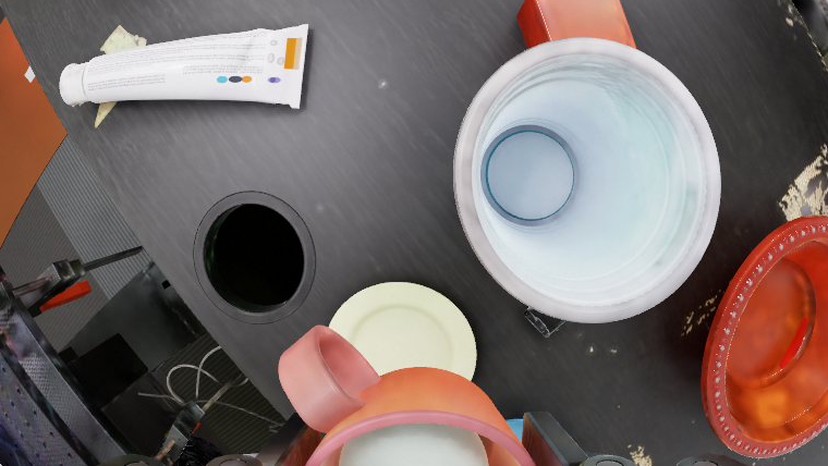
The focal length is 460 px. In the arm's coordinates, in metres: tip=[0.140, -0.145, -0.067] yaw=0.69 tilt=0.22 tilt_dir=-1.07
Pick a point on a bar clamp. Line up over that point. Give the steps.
Bar clamp: pixel (48, 293)
Where the gripper would land: (421, 428)
Offset right in the picture ≈ -0.356 m
Offset up in the picture ≈ -0.011 m, ignoring height (the point only appears above the landing spot because of the viewpoint)
Picture right, in the arm's axes = (cos(yaw), sin(yaw)) = (cos(0.69), sin(0.69)) = (0.771, 0.637)
Picture up, in the arm's axes = (-sin(yaw), cos(yaw)) = (-0.637, 0.771)
Move = offset right · picture right + offset up · picture up = -0.356 · (0.771, 0.637) + (-0.011) · (-0.637, 0.771) = (-0.267, -0.235) m
Target = tip + move = (0.140, -0.145) + (-0.267, -0.235) = (-0.127, -0.380) m
Length of the move = √((-0.267)² + (-0.235)²) = 0.356 m
Already lined up (within 0.02 m)? 0.356 ≥ 0.02, so no
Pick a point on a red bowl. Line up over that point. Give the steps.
Red bowl: pixel (801, 353)
Where the gripper would land: (421, 428)
Offset right in the picture ≈ 0.303 m
Offset up in the picture ≈ -0.045 m, ignoring height (the point only appears above the landing spot because of the viewpoint)
Picture right, in the arm's axes = (cos(yaw), sin(yaw)) = (cos(0.69), sin(0.69)) = (0.771, 0.637)
Picture up, in the arm's axes = (-sin(yaw), cos(yaw)) = (-0.637, 0.771)
Move = offset right · picture right + offset up · picture up = 0.303 · (0.771, 0.637) + (-0.045) · (-0.637, 0.771) = (0.262, 0.158) m
Target = tip + move = (0.140, -0.145) + (0.262, 0.158) = (0.402, 0.013) m
Length of the move = √(0.262² + 0.158²) = 0.306 m
Already lined up (within 0.02 m)? 0.306 ≥ 0.02, so no
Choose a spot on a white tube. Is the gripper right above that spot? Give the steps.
White tube: pixel (227, 63)
Where the gripper would land: (421, 428)
Offset right in the picture ≈ -0.120 m
Offset up in the picture ≈ 0.146 m
Picture right, in the arm's axes = (cos(yaw), sin(yaw)) = (cos(0.69), sin(0.69)) = (0.771, 0.637)
Picture up, in the arm's axes = (-sin(yaw), cos(yaw)) = (-0.637, 0.771)
Move = offset right · picture right + offset up · picture up = -0.120 · (0.771, 0.637) + 0.146 · (-0.637, 0.771) = (-0.186, 0.036) m
Target = tip + move = (0.140, -0.145) + (-0.186, 0.036) = (-0.046, -0.109) m
Length of the move = √((-0.186)² + 0.036²) = 0.189 m
Lined up (within 0.02 m)? 0.189 ≥ 0.02, so no
